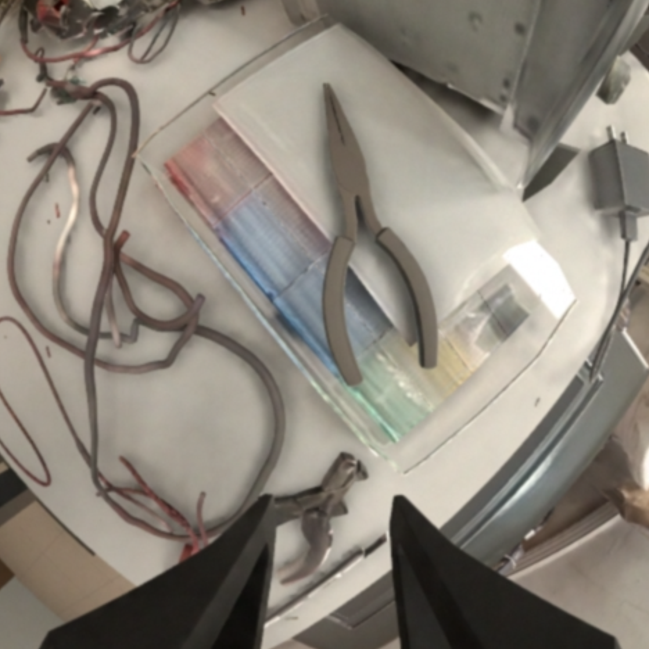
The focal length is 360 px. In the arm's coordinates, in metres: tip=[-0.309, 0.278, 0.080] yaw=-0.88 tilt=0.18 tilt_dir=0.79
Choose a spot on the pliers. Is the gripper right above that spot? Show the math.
Pliers: pixel (332, 308)
Going straight down, the gripper lands at: (336, 409)
Gap right in the image ≈ -0.002 m
Gap up in the image ≈ 0.057 m
Image right, in the arm's axes = (cos(yaw), sin(yaw)) = (cos(-0.88), sin(-0.88)) = (0.637, -0.771)
Image up, in the arm's axes = (-sin(yaw), cos(yaw)) = (0.771, 0.637)
Move = gap right × image right + gap up × image up = -0.002 × (0.637, -0.771) + 0.057 × (0.771, 0.637) = (0.043, 0.038) m
Target = tip + move = (-0.309, 0.278) + (0.043, 0.038) = (-0.266, 0.316) m
Length of the move = √(0.043² + 0.038²) = 0.057 m
Lined up (within 0.02 m)? 0.057 ≥ 0.02, so no
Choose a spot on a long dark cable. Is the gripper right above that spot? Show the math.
Long dark cable: pixel (92, 394)
Going straight down, the gripper lands at: (336, 409)
Gap right in the image ≈ -0.132 m
Gap up in the image ≈ 0.012 m
Image right, in the arm's axes = (cos(yaw), sin(yaw)) = (cos(-0.88), sin(-0.88)) = (0.637, -0.771)
Image up, in the arm's axes = (-sin(yaw), cos(yaw)) = (0.771, 0.637)
Move = gap right × image right + gap up × image up = -0.132 × (0.637, -0.771) + 0.012 × (0.771, 0.637) = (-0.075, 0.109) m
Target = tip + move = (-0.309, 0.278) + (-0.075, 0.109) = (-0.384, 0.387) m
Length of the move = √((-0.075)² + 0.109²) = 0.132 m
Lined up (within 0.02 m)? 0.132 ≥ 0.02, so no
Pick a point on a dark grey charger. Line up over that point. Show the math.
Dark grey charger: pixel (616, 196)
Going straight down, the gripper lands at: (336, 409)
Gap right in the image ≈ 0.164 m
Gap up in the image ≈ 0.126 m
Image right, in the arm's axes = (cos(yaw), sin(yaw)) = (cos(-0.88), sin(-0.88)) = (0.637, -0.771)
Image up, in the arm's axes = (-sin(yaw), cos(yaw)) = (0.771, 0.637)
Move = gap right × image right + gap up × image up = 0.164 × (0.637, -0.771) + 0.126 × (0.771, 0.637) = (0.202, -0.046) m
Target = tip + move = (-0.309, 0.278) + (0.202, -0.046) = (-0.107, 0.232) m
Length of the move = √(0.202² + (-0.046)²) = 0.207 m
Lined up already (within 0.02 m)? 0.207 ≥ 0.02, so no
